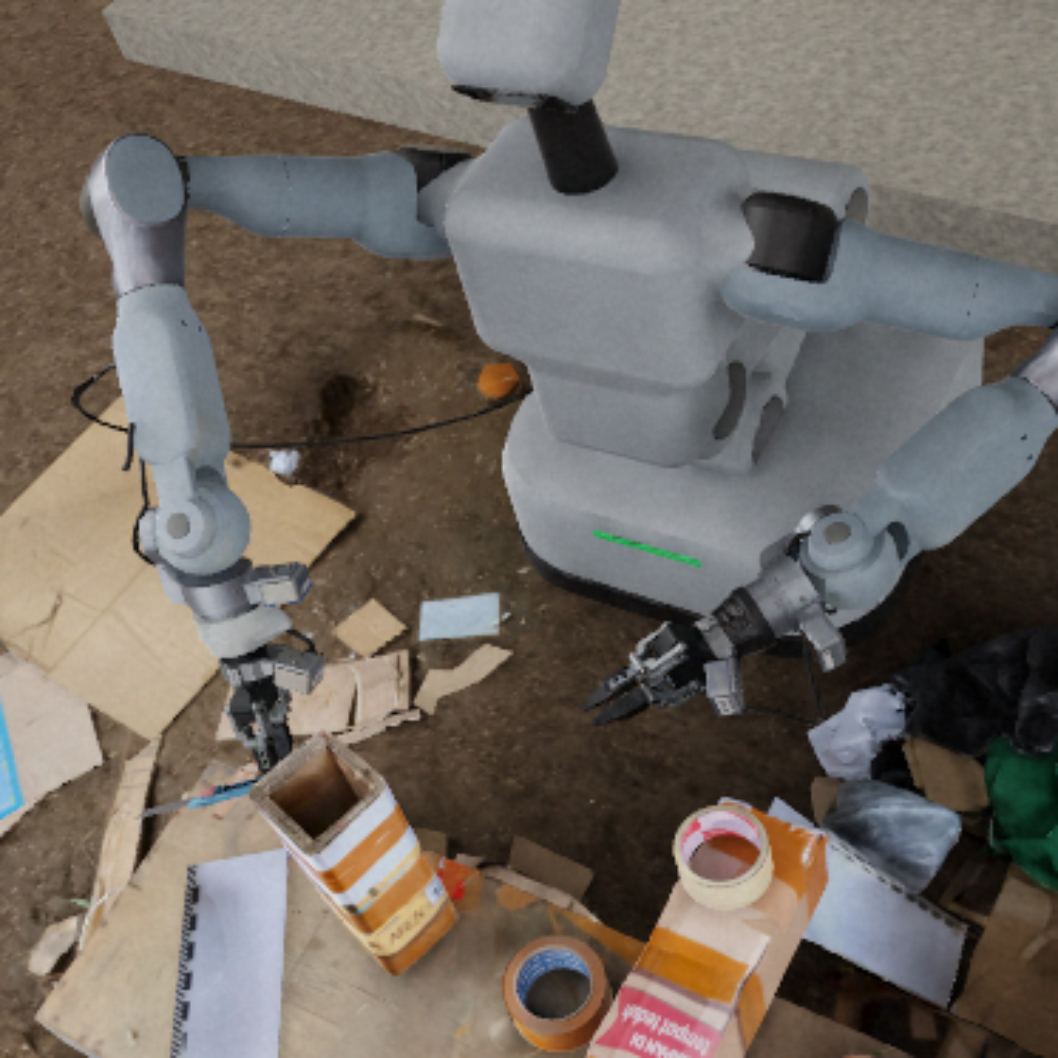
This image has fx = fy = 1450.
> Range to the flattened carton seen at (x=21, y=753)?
Approx. 225 cm
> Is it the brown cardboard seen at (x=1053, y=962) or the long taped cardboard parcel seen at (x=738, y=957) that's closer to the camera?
The long taped cardboard parcel
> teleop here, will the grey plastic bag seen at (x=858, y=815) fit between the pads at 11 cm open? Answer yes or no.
No
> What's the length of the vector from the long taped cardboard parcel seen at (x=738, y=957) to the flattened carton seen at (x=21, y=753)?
Approx. 130 cm
